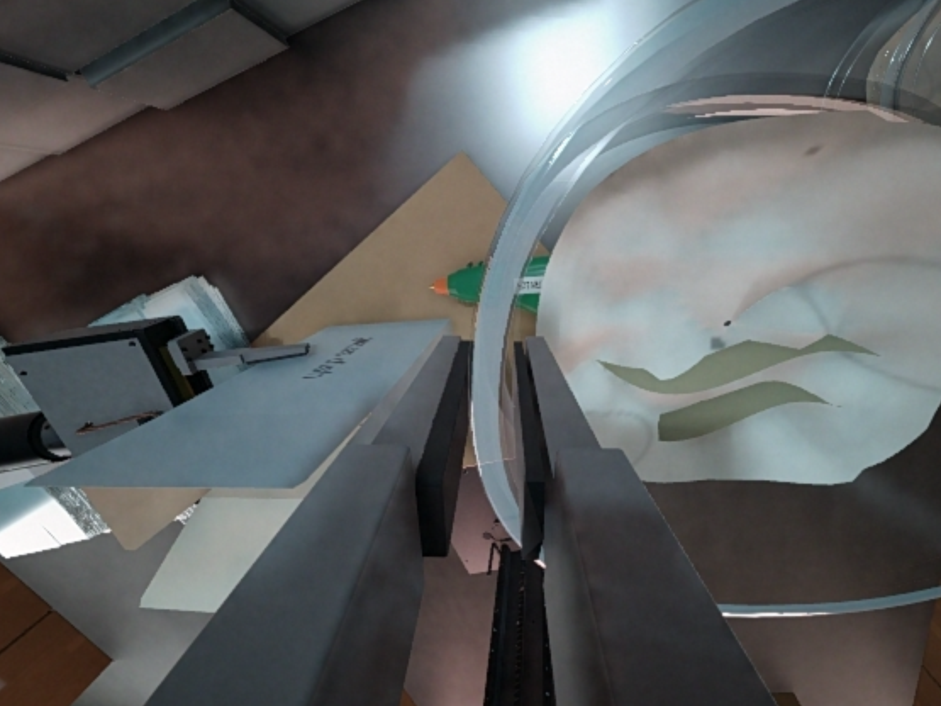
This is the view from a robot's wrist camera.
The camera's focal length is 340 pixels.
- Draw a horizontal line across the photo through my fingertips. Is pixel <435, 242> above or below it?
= Above
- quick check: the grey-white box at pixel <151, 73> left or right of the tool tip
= left
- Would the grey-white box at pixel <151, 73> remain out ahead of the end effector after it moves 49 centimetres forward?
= No
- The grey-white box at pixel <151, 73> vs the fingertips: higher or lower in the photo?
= Higher
